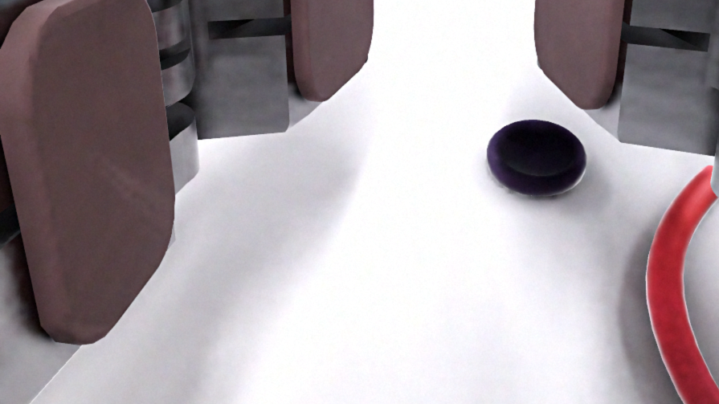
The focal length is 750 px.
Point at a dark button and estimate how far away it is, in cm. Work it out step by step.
Pixel: (547, 167)
Edge pixels: (486, 157), (587, 157)
Span in the image = 587 − 486 = 101 px
Real span ≈ 2.2 cm
Depth = focal length × real span / span in the image = 750 × 2.2 / 101 = 16.3 cm
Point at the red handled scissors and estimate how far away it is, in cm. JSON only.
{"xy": [694, 193], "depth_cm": 15.5}
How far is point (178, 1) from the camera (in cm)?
9.5
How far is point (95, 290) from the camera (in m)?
0.06
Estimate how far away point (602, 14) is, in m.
0.11
